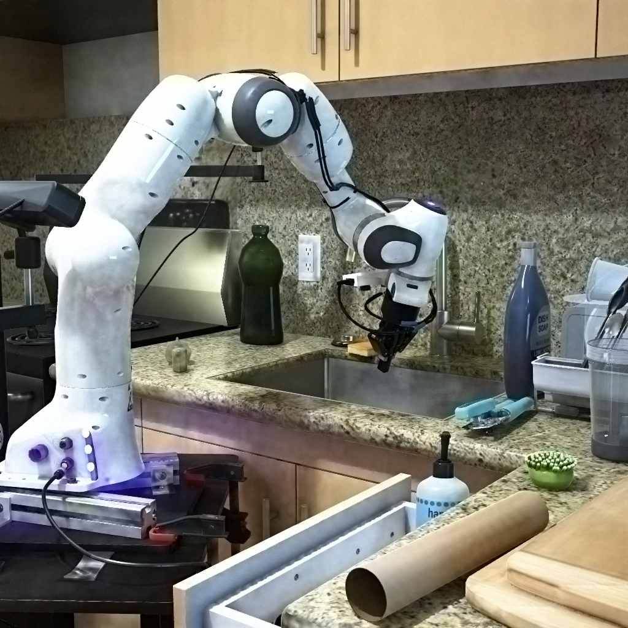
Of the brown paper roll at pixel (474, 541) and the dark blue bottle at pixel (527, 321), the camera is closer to the brown paper roll.
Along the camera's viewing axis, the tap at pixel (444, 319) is 1.93 metres out.
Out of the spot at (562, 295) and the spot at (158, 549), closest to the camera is the spot at (158, 549).
